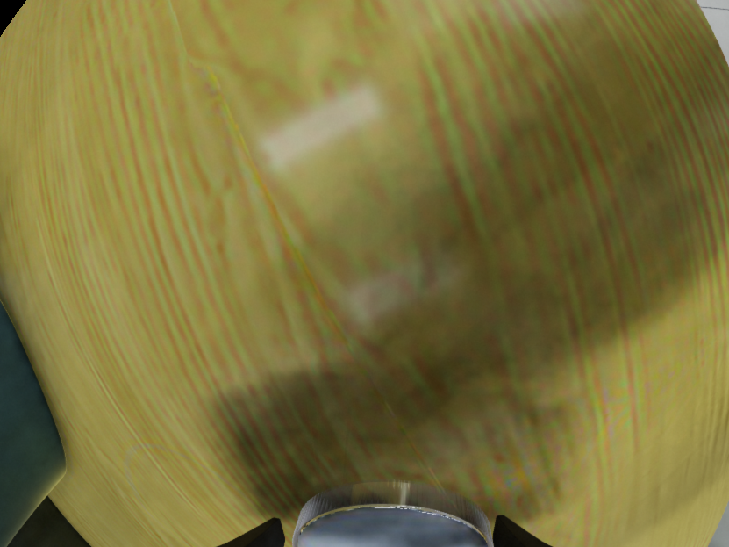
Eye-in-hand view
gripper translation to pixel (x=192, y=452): 0.085 meters to the left, then 0.028 meters up, then 0.005 meters forward.
